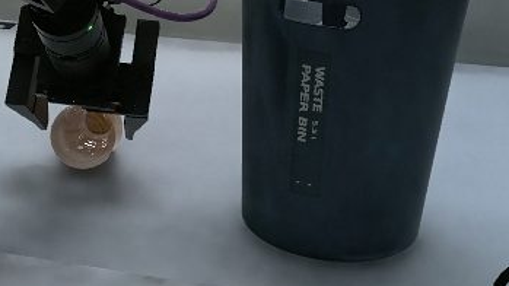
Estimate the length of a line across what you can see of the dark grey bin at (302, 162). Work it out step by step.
Physical size ≈ 16.6 cm
Edges: (242, 97), (447, 97)
Apparent size = 447 - 242 = 205 px
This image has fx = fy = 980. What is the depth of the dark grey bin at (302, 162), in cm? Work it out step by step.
Distance = focal length · physical size / apparent size = 980 · 16.6 / 205 = 79.4 cm
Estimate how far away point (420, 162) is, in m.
0.804
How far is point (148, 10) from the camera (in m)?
0.747
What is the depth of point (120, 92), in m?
0.895
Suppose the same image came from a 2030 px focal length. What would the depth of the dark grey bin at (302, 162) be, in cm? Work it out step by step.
Distance = focal length · physical size / apparent size = 2030 · 16.6 / 205 = 164.4 cm
